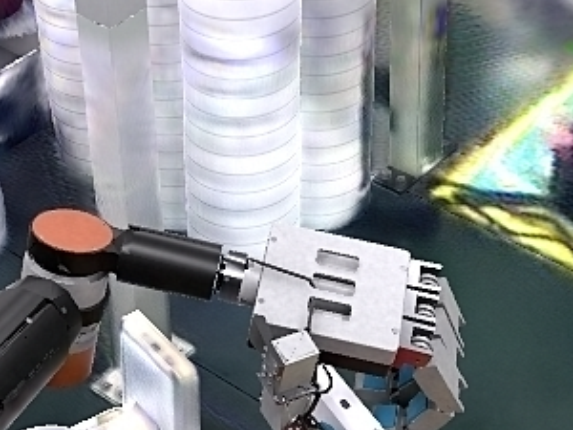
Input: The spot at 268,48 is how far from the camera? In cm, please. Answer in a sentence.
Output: I'd say 155 cm.
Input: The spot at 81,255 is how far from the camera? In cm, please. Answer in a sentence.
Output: I'd say 131 cm.
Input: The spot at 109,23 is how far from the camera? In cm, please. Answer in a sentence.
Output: I'd say 135 cm.
